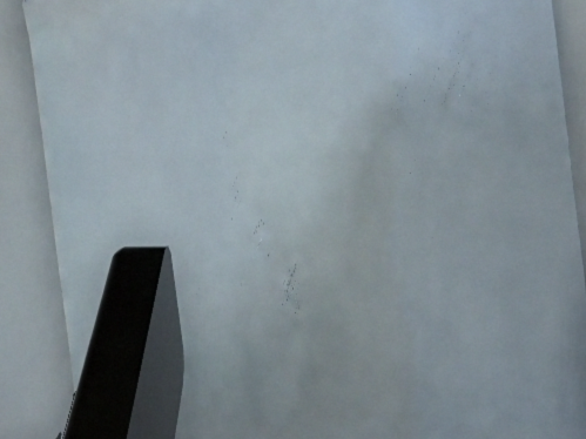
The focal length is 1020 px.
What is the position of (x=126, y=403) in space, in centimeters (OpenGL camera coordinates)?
(-1.6, -1.7, -9.9)

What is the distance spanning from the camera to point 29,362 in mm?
164

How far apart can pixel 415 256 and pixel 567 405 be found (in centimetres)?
3.2

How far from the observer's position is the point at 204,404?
0.526 ft

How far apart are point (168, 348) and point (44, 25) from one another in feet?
0.216

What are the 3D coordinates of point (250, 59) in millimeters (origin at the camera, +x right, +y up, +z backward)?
(-7, 25, -159)

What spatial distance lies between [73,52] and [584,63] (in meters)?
0.079

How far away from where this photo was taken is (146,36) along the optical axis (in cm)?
15.9

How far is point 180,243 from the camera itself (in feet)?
0.525

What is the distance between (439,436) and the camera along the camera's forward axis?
15.6 cm

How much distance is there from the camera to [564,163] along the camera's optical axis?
155 mm

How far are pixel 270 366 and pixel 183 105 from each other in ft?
0.140

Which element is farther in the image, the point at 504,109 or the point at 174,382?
the point at 504,109

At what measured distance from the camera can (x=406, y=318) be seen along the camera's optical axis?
0.515 feet

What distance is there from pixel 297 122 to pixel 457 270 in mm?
34

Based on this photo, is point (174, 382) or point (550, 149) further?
point (550, 149)

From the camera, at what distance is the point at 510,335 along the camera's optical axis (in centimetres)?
15.6

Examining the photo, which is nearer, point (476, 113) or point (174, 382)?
point (174, 382)

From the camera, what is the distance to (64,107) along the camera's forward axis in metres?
0.161

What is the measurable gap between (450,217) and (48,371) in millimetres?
68

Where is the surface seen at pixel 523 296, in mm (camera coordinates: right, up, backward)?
(35, -12, -156)
